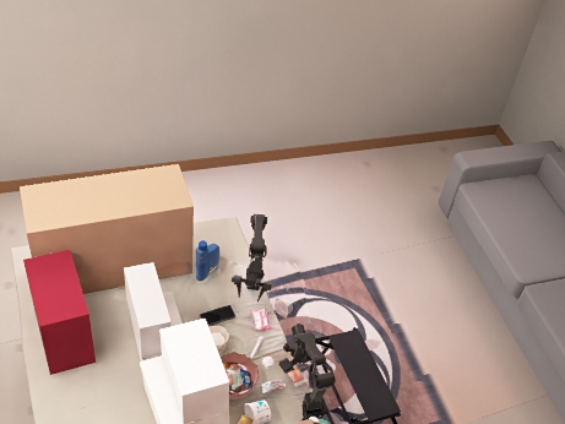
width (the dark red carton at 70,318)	0.2 m.
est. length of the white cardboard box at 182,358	0.4 m.
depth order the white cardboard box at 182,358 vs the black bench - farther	The black bench.
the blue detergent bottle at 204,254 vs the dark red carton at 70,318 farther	The blue detergent bottle.
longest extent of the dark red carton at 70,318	0.5 m.
